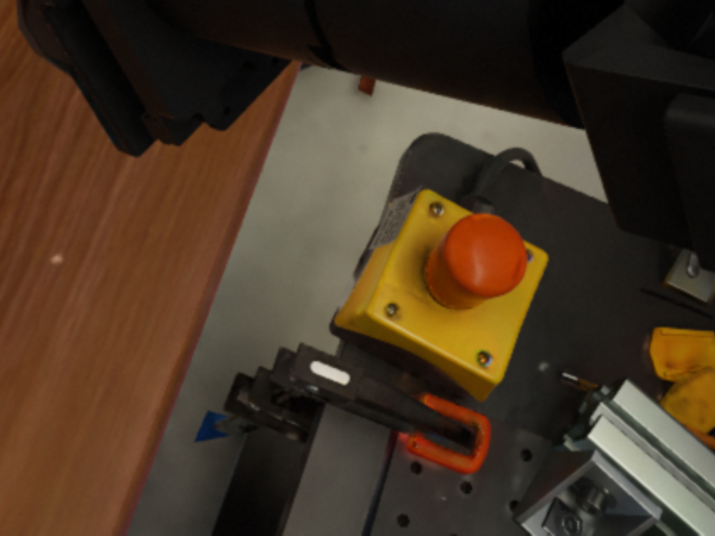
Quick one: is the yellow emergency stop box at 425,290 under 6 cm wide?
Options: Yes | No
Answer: No
